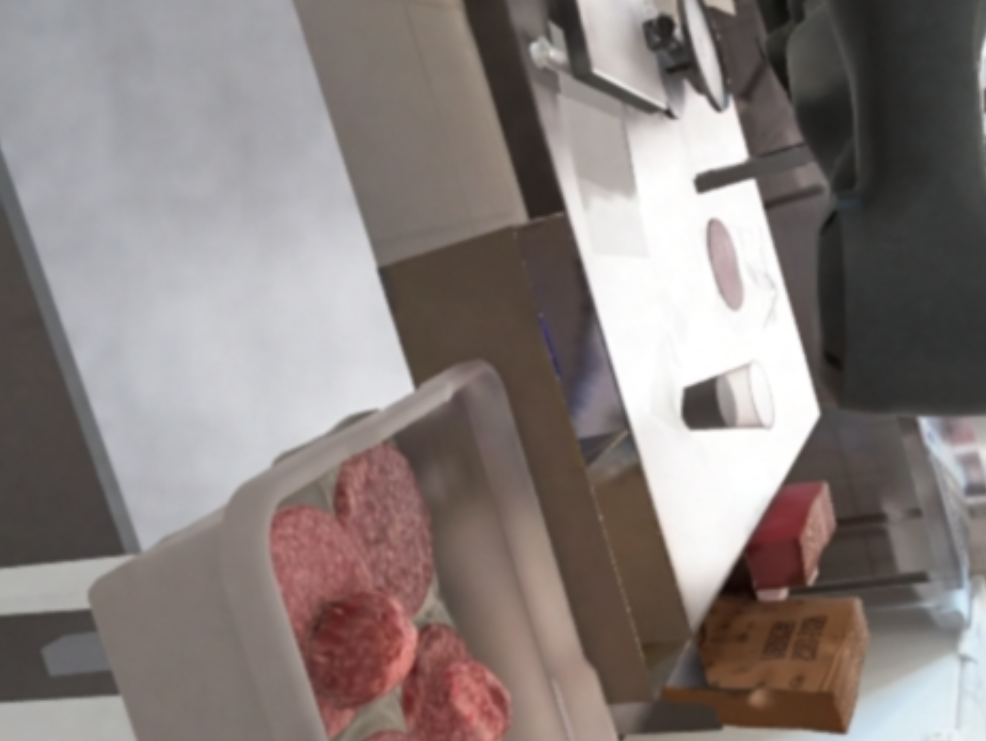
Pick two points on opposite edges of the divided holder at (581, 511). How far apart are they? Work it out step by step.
Actual size ≈ 40.5 cm
Edge pixels: (469, 239), (612, 704)
Size in pixels = √((612 − 469)² + (704 − 239)²) = 486 px
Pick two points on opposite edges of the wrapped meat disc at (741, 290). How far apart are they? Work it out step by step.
Actual size ≈ 14.4 cm
Edge pixels: (724, 224), (754, 335)
Size in pixels = √((754 − 724)² + (335 − 224)²) = 115 px
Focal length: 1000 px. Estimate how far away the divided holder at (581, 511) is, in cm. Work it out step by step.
Distance = focal length × actual size ÷ size in pixels = 1000 × 40.5 ÷ 486 = 83.3 cm
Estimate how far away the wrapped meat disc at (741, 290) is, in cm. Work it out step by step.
Distance = focal length × actual size ÷ size in pixels = 1000 × 14.4 ÷ 115 = 125.2 cm
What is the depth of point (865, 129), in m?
0.377
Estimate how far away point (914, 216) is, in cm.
35.3
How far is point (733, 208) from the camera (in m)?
1.382
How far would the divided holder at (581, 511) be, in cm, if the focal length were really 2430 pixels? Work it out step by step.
Distance = focal length × actual size ÷ size in pixels = 2430 × 40.5 ÷ 486 = 202.5 cm
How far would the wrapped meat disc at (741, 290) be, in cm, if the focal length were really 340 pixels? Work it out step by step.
Distance = focal length × actual size ÷ size in pixels = 340 × 14.4 ÷ 115 = 42.6 cm
